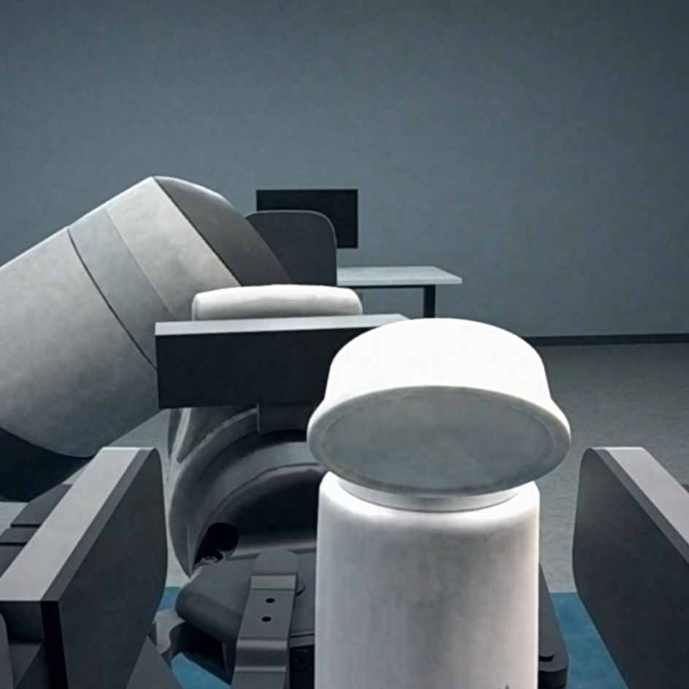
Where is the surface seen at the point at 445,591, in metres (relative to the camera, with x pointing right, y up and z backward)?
(0.015, -0.036, -0.111)

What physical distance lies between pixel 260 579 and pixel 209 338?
0.267 feet

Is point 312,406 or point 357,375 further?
point 312,406

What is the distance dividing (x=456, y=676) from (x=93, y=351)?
0.24 metres

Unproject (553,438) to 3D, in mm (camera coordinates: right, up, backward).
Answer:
(24, -11, -88)

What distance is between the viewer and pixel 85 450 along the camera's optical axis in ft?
1.12

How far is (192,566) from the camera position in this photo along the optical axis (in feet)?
0.78

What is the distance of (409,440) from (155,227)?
0.830 ft

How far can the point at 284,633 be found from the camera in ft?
0.61

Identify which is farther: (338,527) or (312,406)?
(312,406)

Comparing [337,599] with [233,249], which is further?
[233,249]

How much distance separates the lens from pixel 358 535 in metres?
0.11

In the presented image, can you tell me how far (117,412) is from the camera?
33.3 cm

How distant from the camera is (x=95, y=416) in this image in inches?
12.92

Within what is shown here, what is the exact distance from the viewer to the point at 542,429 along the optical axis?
87 millimetres

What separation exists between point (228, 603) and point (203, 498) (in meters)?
0.06

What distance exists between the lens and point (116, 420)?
337 mm
